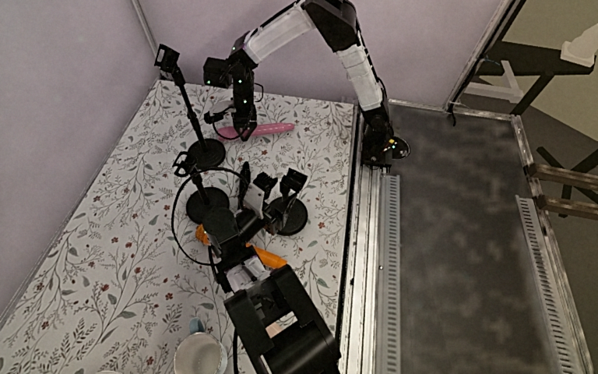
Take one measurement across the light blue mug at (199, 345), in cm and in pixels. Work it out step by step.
True size ≈ 7.7 cm
Endpoints: (178, 345), (222, 345)
Apparent size = 222 - 178 = 44 px
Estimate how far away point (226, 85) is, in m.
0.81
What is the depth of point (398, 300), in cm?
70.2
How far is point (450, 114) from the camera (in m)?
1.03
